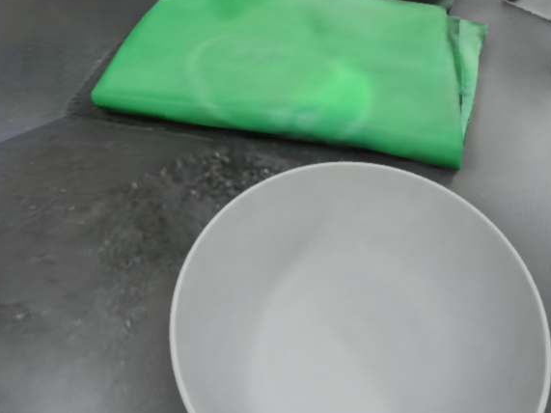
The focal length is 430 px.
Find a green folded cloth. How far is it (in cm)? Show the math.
Position in the image: (206, 44)
Edge pixels: (134, 28), (474, 91)
Span in pixels = √((474 − 134)² + (91 − 28)²) = 346 px
True span ≈ 33.9 cm
Depth = focal length × true span ÷ span in pixels = 430 × 33.9 ÷ 346 = 42.1 cm
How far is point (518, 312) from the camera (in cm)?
21.3
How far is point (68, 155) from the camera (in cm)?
35.6
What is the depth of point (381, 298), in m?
0.26
